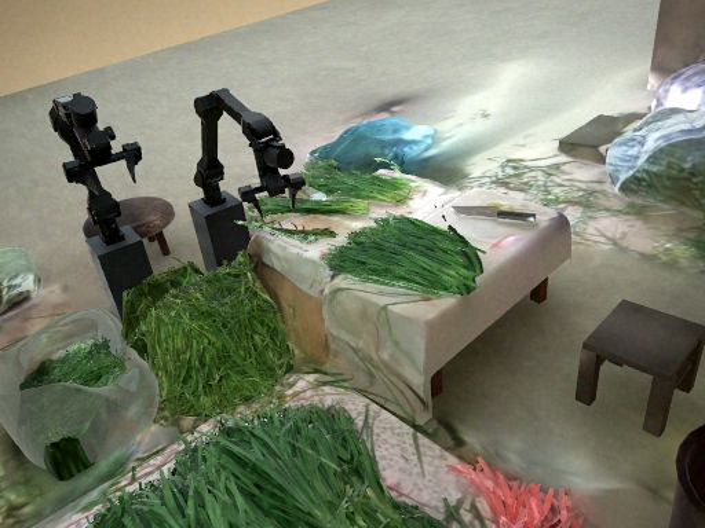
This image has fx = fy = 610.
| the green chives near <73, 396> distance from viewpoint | 1.4 metres |
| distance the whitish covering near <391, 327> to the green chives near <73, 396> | 0.7 metres |
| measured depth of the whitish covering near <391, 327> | 1.5 metres |
